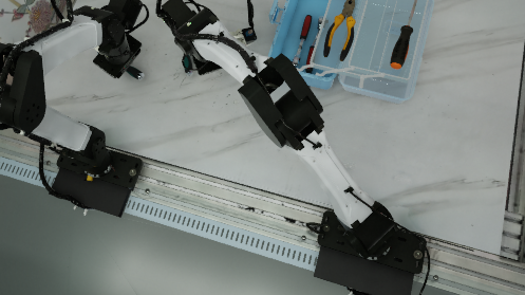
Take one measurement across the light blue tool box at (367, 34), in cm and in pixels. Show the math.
Physical size ≈ 35.4 cm
Edges: (268, 15), (424, 45)
Apparent size = sqrt((424 - 268)^2 + (45 - 15)^2) = 159 px
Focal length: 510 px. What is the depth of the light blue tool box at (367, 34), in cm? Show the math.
Distance = focal length * physical size / apparent size = 510 * 35.4 / 159 = 113.5 cm
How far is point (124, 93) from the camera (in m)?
1.254
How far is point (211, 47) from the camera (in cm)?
87.6
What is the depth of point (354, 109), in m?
1.140
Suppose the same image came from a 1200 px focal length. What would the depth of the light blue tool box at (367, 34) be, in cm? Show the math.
Distance = focal length * physical size / apparent size = 1200 * 35.4 / 159 = 267.2 cm
